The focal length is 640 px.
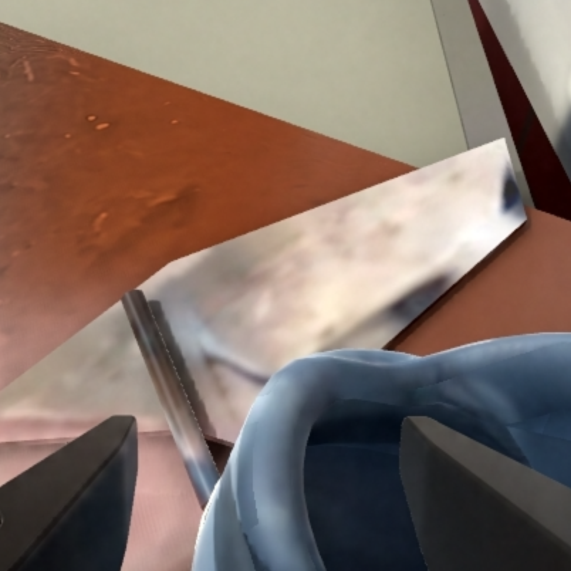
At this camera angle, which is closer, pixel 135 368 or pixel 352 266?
pixel 135 368

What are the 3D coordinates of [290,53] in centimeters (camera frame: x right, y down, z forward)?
(0.3, -15.6, 42.3)

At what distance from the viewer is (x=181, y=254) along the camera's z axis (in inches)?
10.94

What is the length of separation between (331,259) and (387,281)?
25 mm

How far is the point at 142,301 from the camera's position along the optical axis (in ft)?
0.806

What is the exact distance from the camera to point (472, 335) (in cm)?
25.5

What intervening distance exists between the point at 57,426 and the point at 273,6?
1.171 ft

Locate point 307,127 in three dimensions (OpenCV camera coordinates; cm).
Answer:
(1.3, -9.3, 37.5)

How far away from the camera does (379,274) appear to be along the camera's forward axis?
26.7cm

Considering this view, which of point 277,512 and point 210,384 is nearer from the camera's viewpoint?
point 277,512

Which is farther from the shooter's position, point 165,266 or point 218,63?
point 218,63

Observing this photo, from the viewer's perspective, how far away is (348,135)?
0.369m

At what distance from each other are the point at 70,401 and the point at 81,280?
0.199ft

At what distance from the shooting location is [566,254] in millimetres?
281

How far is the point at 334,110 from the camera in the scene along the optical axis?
38.4cm

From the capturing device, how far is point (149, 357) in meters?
0.230

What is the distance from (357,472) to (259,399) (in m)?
0.083
